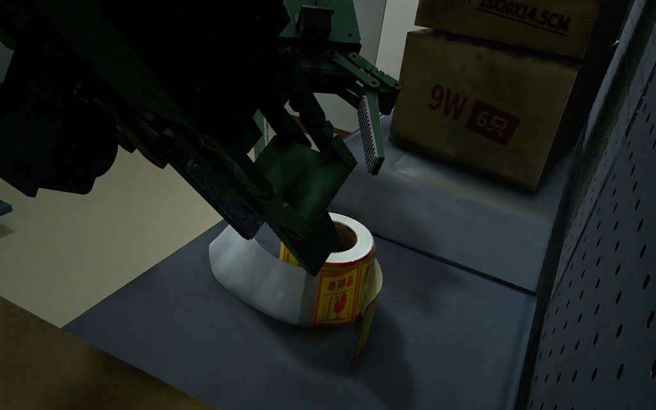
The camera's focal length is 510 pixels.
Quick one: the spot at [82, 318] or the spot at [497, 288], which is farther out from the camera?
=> spot at [497, 288]
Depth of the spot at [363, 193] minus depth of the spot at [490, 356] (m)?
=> 0.190
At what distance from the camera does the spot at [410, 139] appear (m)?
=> 0.654
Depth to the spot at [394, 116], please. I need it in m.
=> 0.654
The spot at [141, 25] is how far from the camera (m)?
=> 0.097
